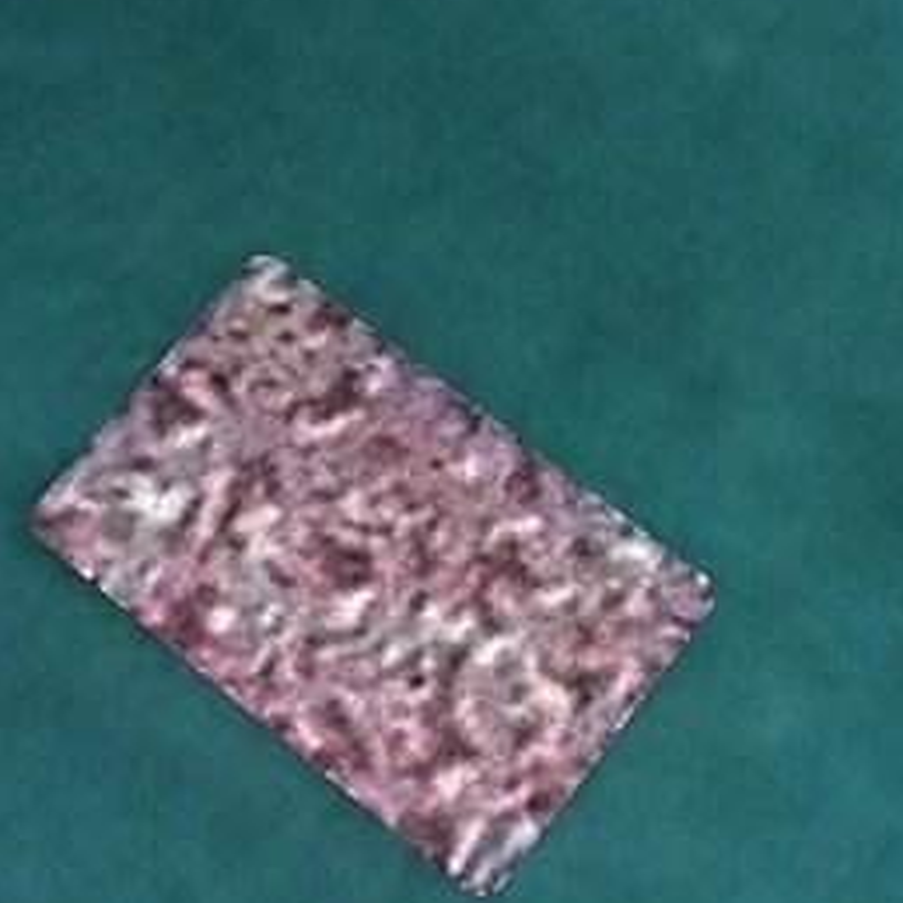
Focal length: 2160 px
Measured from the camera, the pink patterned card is 305 millimetres away.
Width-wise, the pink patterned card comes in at 55 millimetres.
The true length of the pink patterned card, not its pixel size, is 85 millimetres.
